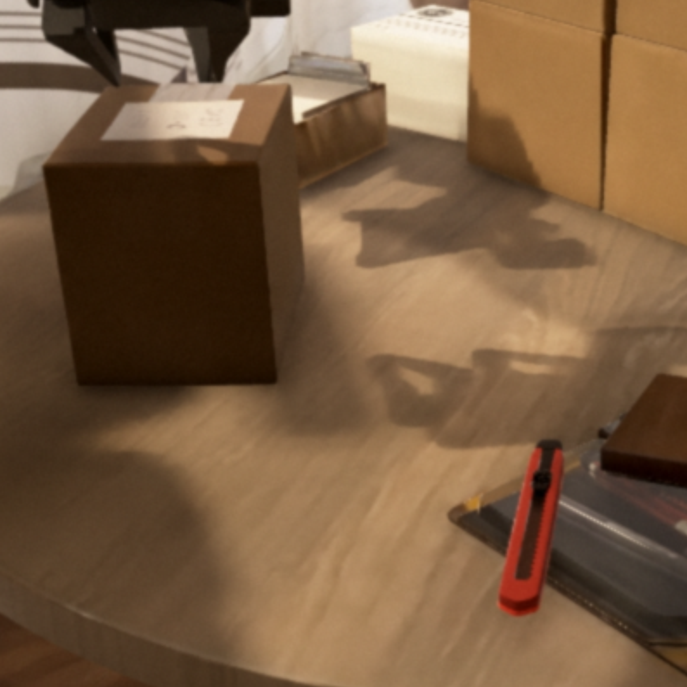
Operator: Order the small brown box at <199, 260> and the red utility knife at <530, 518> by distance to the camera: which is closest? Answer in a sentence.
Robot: Measured from the camera, the closer of the small brown box at <199, 260> and the red utility knife at <530, 518> is the red utility knife.
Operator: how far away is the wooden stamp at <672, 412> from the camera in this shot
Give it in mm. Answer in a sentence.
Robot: The distance between the lens and the wooden stamp at <672, 412> is 649mm.
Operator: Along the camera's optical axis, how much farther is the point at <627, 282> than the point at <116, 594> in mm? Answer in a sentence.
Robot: From the camera, the point at <627, 282> is more distant than the point at <116, 594> by 269mm.
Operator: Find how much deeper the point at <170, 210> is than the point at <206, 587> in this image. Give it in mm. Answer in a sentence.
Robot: Taking the point at <206, 587> as the reference, the point at <170, 210> is farther away by 125mm.
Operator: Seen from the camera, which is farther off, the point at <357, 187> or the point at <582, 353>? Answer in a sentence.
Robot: In terms of distance to the camera, between the point at <357, 187> and the point at <582, 353> the larger belongs to the point at <357, 187>.
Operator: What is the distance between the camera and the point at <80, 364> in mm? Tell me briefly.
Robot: The depth of the point at <80, 364> is 774mm.
